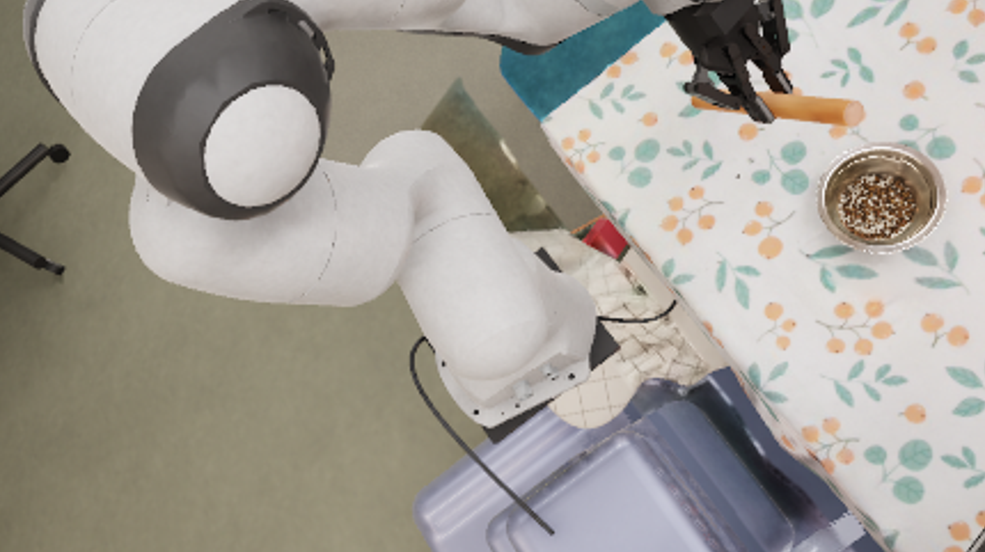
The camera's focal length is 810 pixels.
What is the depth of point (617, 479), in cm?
95.0
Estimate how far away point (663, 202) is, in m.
1.049
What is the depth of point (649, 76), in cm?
110.1
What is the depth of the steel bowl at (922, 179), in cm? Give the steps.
Actual size ≈ 13.5 cm
Opposite edges: (880, 142), (880, 254)
Apparent size = 254 - 142 = 112 px
Depth = focal length × actual size / apparent size = 810 × 13.5 / 112 = 97.6 cm
